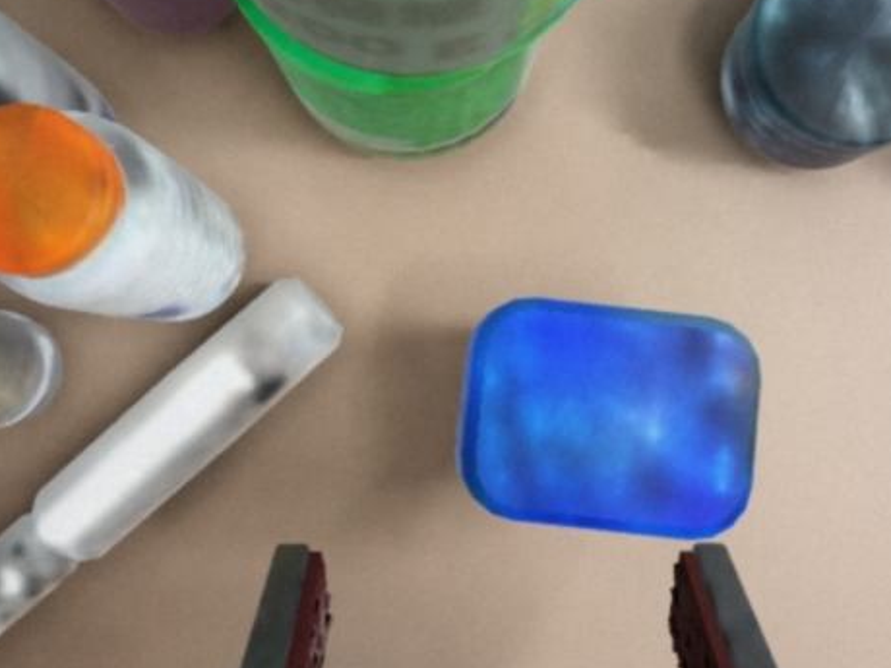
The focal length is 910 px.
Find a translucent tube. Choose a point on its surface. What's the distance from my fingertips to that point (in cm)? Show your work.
Where the fingertips would meet: pixel (499, 586), depth ≈ 15.1 cm
Translucent tube: pixel (95, 477), depth ≈ 25.9 cm
Ahead = object depth - fingertip depth = 25.9 - 15.1 = 10.8 cm
Right of the fingertips ≈ -11.0 cm
Down from the fingertips ≈ 0.0 cm
Straight-line distance = sqrt(ahead^2 + right^2 + down^2) = sqrt(10.8^2 + (-11.0)^2 + 0.0^2) = 15.4 cm
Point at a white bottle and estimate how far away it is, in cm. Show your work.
Pixel: (171, 248)
Opposite edges: (101, 313), (165, 155)
Apparent size = sqrt((165 - 101)^2 + (313 - 155)^2) = 170 px
Physical size ≈ 4.0 cm
Depth = focal length * physical size / apparent size = 910 * 4.0 / 170 = 21.4 cm
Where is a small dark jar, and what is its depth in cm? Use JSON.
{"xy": [766, 134], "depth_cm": 26.7}
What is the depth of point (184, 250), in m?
0.221
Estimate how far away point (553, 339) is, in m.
0.198
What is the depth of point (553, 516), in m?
0.196
